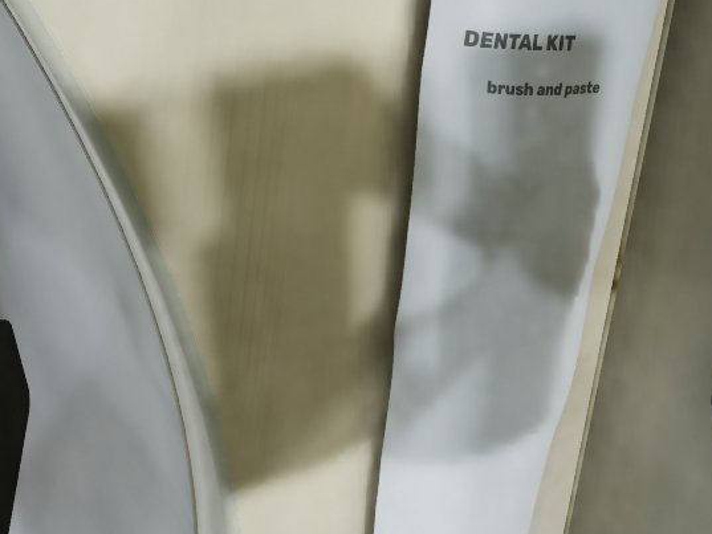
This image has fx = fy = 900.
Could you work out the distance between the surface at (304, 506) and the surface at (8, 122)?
Straight line: 4.3 in.
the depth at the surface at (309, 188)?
It's roughly 4.9 in from the lens.
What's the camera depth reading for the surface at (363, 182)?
The surface at (363, 182) sits about 5.1 in away.
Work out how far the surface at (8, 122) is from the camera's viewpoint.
Maybe 7.8 in.
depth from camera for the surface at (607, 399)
Close to 7.0 in.
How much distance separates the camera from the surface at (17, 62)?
Maybe 6.5 in.
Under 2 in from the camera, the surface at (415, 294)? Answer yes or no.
no
